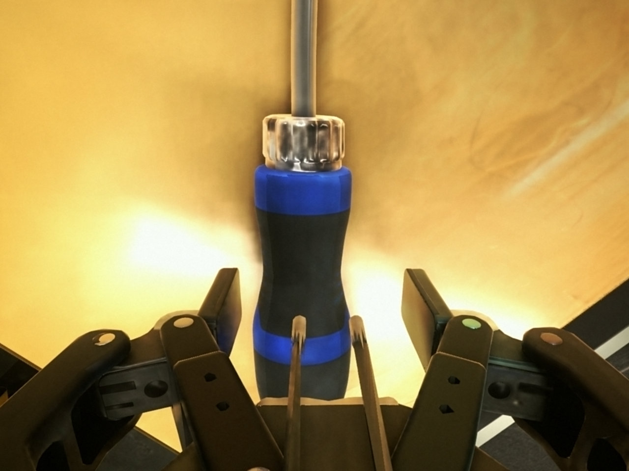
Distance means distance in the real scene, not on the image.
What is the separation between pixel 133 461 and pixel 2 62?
1.617 m

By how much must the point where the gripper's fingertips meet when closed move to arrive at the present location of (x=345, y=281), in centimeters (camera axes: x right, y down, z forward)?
(1.1, 0.2, 2.0)

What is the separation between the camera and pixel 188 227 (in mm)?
173

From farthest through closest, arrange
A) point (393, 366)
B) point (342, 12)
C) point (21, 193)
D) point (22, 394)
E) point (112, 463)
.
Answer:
point (112, 463) > point (393, 366) > point (21, 193) > point (342, 12) > point (22, 394)

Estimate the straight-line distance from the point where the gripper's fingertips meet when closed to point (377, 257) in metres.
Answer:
0.030

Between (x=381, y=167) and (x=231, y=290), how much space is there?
2.96 inches

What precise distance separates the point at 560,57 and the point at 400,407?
0.138 meters

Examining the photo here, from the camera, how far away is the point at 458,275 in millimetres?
182

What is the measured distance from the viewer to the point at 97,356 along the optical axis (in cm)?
9.8

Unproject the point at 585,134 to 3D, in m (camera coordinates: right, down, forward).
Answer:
(0.104, -0.039, 0.160)

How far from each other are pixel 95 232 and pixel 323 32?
122 mm

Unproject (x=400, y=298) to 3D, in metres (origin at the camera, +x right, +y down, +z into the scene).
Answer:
(0.039, 0.028, 0.186)

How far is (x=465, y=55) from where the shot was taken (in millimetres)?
149

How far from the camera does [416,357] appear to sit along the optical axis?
0.198 metres

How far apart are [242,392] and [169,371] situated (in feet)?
0.090

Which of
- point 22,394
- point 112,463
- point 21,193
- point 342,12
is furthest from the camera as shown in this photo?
point 112,463

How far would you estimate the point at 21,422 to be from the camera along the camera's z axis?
80 millimetres

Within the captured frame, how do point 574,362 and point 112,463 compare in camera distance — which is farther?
point 112,463

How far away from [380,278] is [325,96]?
0.263 ft

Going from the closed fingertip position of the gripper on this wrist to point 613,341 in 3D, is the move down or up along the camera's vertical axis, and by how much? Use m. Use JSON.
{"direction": "down", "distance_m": 0.074}

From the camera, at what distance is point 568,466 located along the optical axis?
9.6 centimetres

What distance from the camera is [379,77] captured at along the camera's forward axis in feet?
0.498

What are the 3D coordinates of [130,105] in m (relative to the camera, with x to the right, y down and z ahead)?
(-0.069, -0.049, 0.155)

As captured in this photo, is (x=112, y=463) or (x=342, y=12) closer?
(x=342, y=12)

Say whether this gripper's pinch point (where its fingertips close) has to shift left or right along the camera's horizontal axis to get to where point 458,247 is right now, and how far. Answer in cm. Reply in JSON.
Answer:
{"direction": "right", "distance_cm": 5.9}

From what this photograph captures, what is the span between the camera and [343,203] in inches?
5.59

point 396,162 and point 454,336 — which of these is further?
point 396,162
